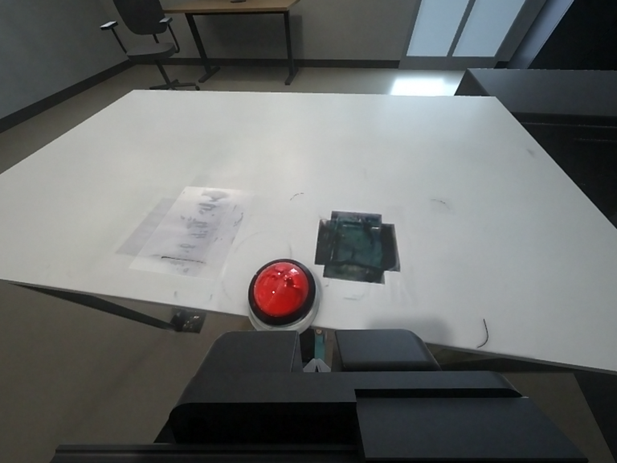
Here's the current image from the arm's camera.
Of the two, the spot at pixel <77, 316> and the red button at <290, 305>, which is closest to the camera? Format: JSON -> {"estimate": "red button at <290, 305>"}
Of the two, the spot at pixel <214, 321> and the spot at pixel <190, 424>, which is closest to the camera? Format: JSON -> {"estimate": "spot at pixel <190, 424>"}
Of the two, the spot at pixel <226, 190> and the spot at pixel <15, 326>, which is closest to the camera? Format: JSON -> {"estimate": "spot at pixel <226, 190>"}
If I'm looking through this camera, how far away is the spot at pixel <148, 362>? In inches, please. No need to be exact. Format: JSON -> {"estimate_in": 36}
Distance from the spot at pixel <20, 414> to the red button at <290, 305>? In inches, please. No need to be exact. Format: JSON -> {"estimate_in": 57}
How far into the scene is the spot at pixel <20, 414>, counting from the camera? In inches, please. No need to be exact. Format: JSON -> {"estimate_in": 33}
How far apart, point to point, are the spot at pixel <15, 326> and the spot at pixel <226, 190>? In inches, please. No need to be exact. Format: JSON -> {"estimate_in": 61}
How far from the spot at pixel <77, 316> is the spot at pixel <148, 362>? In inches, please. No need to be exact. Format: JSON -> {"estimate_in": 20}
